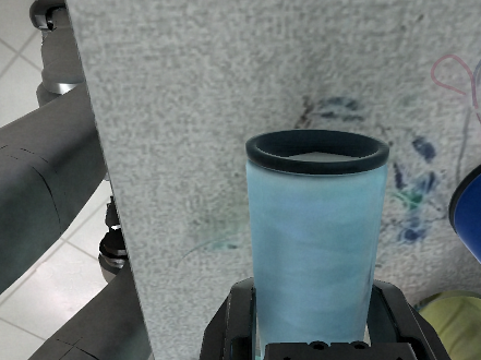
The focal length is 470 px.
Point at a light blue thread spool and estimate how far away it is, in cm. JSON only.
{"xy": [300, 263], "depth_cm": 15.4}
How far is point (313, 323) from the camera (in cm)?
16.0
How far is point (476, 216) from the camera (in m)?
0.23
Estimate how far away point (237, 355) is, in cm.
14.2
